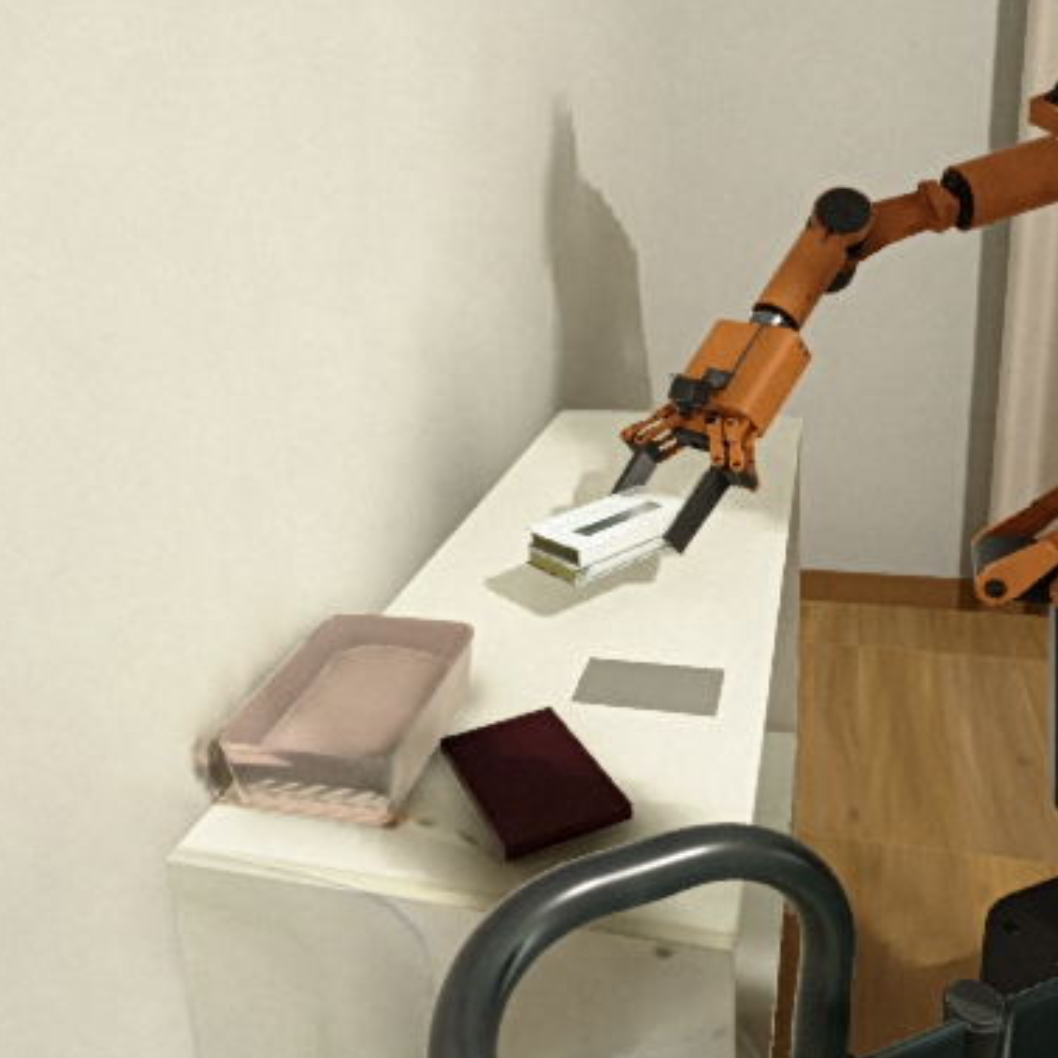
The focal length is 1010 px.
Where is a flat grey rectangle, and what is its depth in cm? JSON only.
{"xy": [601, 674], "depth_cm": 66.6}
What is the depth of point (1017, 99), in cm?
179.4
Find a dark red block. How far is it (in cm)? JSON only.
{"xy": [534, 809], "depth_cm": 53.0}
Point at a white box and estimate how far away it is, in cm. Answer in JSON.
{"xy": [624, 514], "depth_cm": 79.4}
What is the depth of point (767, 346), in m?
0.796
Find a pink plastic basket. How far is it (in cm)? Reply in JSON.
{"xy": [363, 733], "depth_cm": 56.8}
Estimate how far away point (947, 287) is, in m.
1.924
